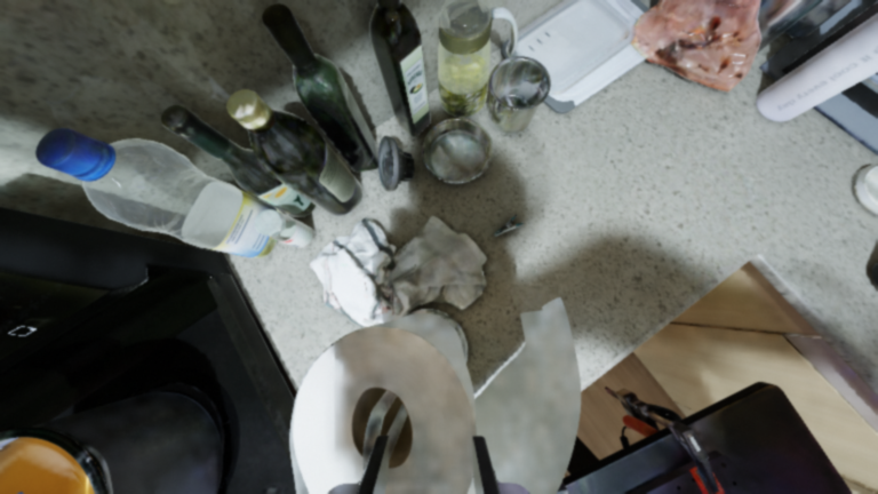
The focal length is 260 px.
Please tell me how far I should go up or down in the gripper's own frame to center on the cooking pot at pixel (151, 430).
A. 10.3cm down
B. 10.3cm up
A.
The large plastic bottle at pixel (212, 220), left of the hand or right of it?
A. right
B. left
B.
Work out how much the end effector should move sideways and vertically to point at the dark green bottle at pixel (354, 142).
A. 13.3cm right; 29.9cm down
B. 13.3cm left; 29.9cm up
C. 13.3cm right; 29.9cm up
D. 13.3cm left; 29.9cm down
B.
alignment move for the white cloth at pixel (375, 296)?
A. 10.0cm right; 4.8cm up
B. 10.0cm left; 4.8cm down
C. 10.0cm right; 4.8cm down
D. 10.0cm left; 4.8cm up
D.
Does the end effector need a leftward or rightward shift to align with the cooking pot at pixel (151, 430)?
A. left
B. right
A.
